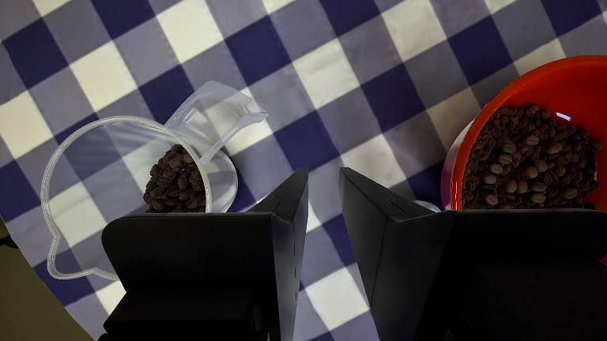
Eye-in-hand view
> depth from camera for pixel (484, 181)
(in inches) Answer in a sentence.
From the viewpoint of this photo, pixel (484, 181) is 7.3 in away.
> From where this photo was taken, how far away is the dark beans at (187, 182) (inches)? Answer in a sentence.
The depth at the dark beans at (187, 182) is 6.9 in.
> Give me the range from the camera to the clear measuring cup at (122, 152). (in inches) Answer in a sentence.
Measured from the camera, the clear measuring cup at (122, 152) is 5.9 in away.
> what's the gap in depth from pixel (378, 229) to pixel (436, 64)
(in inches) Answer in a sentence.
Taking pixel (378, 229) as the reference, pixel (436, 64) is farther away by 5.1 in.
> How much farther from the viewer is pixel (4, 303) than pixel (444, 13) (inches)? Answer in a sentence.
Pixel (4, 303) is farther from the camera than pixel (444, 13) by 31.1 in.
